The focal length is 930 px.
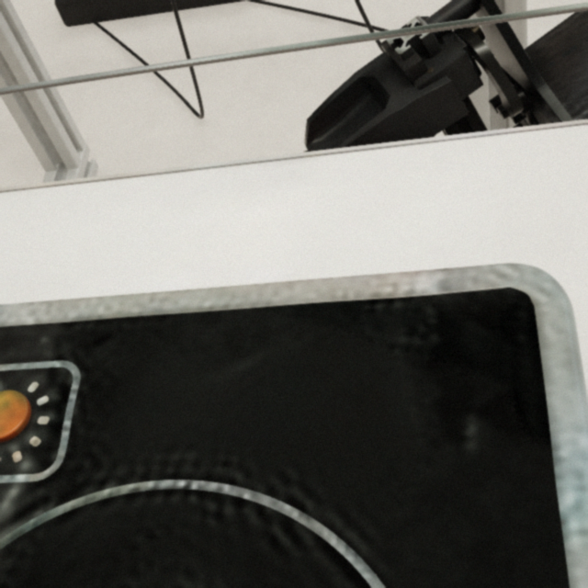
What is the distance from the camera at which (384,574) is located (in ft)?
0.540

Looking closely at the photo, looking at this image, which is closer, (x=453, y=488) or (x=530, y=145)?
(x=453, y=488)

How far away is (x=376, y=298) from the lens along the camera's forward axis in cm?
20.1

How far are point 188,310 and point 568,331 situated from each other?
8.2cm

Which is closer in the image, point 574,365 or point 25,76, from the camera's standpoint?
point 574,365

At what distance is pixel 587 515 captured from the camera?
0.163 metres

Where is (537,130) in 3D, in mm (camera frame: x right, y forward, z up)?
(59, 226, 40)

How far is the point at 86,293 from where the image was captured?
0.738ft

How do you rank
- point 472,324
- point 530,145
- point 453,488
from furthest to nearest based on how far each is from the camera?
point 530,145
point 472,324
point 453,488

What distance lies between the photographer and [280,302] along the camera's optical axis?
20.6cm

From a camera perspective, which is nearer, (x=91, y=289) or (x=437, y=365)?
(x=437, y=365)

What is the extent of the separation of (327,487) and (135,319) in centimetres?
6.3

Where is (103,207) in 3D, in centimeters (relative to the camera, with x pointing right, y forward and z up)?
(-5.0, 24.2, 2.3)

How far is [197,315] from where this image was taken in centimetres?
20.9

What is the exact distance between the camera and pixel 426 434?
0.179 m

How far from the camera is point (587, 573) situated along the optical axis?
157 millimetres

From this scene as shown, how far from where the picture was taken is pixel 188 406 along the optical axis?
7.66 inches

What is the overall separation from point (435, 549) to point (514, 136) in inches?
4.24

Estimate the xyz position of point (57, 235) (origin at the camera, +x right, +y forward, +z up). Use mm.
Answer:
(-61, 239, 15)

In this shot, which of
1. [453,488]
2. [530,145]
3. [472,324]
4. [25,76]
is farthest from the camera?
[25,76]

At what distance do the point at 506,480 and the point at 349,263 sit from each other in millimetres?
65

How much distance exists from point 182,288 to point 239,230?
0.021m

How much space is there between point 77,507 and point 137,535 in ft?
0.049
